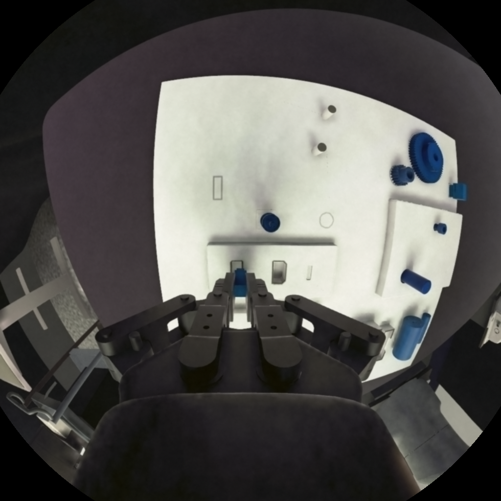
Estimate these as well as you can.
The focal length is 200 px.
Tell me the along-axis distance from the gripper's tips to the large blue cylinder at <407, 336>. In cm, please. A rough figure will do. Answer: Roughly 1 centimetre.
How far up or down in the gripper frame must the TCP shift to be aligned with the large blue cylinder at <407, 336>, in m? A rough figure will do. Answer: Move 0.09 metres down.
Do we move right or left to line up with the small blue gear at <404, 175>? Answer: Right.
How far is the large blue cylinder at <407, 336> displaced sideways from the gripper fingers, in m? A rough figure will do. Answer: Right 0.21 metres.
